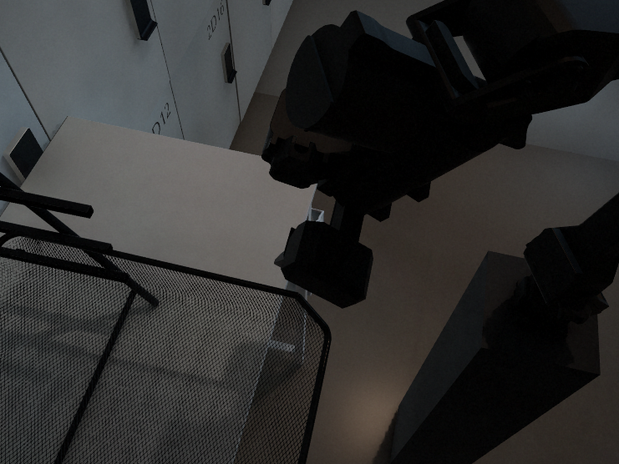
What's the z-distance of the spot at 561,463 from the camera? Reply in plain English. Roughly 130.8 cm.
What distance is the spot at 46,39 from the camera at? Reply in plain English. Somewhere near 77.4 cm.
How far off is the spot at 134,287 from whoever took this picture? Reply in plain English. The camera is 64.3 cm from the spot at 134,287.
How far back from the lens is the spot at 493,17? Reply in plain English. Depth: 29.2 cm.
Camera distance of the spot at 357,321? Reply in plain English. Its depth is about 149.3 cm.
